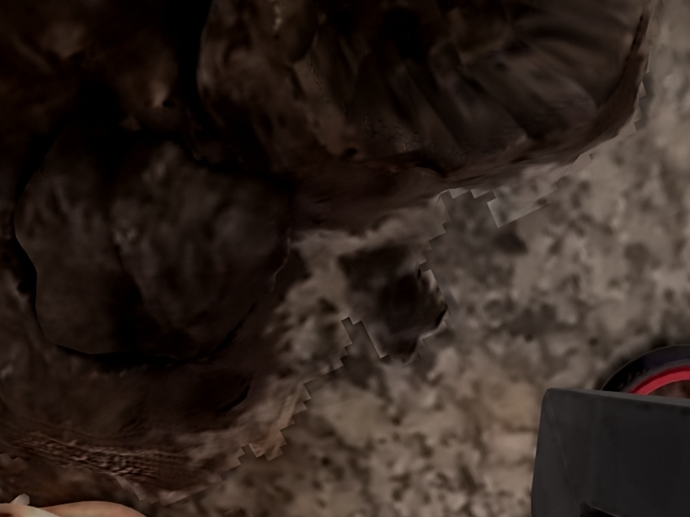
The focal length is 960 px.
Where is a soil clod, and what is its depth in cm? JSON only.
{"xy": [181, 275], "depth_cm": 18.4}
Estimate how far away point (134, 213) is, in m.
0.18
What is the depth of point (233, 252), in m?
0.18
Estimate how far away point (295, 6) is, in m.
0.17
